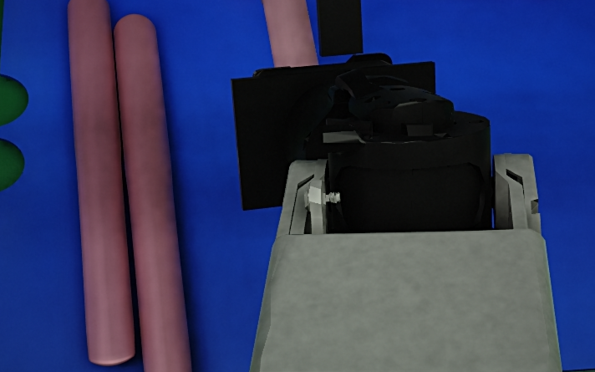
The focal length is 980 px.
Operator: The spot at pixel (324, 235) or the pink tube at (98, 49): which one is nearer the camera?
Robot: spot at pixel (324, 235)
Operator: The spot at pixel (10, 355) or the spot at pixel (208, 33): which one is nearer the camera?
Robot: spot at pixel (10, 355)
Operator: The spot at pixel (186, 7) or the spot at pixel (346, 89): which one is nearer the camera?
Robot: spot at pixel (346, 89)
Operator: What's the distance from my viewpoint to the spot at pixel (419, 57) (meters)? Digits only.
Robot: 0.689
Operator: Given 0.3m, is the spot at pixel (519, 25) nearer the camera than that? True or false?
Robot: false
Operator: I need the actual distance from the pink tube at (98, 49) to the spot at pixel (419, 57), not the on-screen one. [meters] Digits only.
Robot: 0.220
